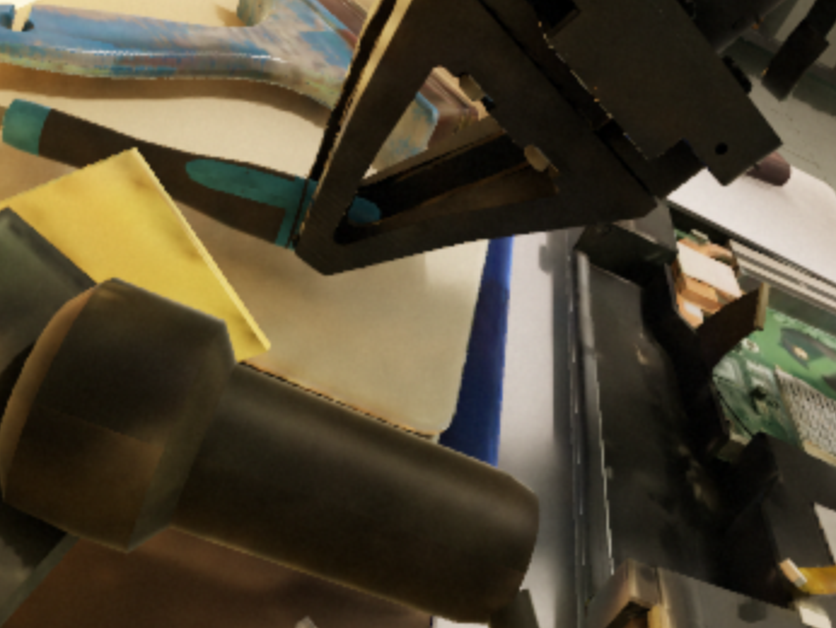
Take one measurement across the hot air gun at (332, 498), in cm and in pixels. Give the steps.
Actual span: about 5.7 cm
Endpoints: (19, 376), (524, 574)
Apparent span = sqrt((524 - 19)^2 + (574 - 376)^2) = 542 px
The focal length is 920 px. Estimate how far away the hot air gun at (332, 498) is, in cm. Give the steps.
Distance = focal length * actual span / apparent span = 920 * 5.7 / 542 = 9.7 cm
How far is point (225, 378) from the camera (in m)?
0.100
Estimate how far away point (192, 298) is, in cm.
11.6
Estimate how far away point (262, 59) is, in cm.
29.4
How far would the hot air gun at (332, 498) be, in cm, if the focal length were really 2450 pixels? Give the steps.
Distance = focal length * actual span / apparent span = 2450 * 5.7 / 542 = 25.8 cm
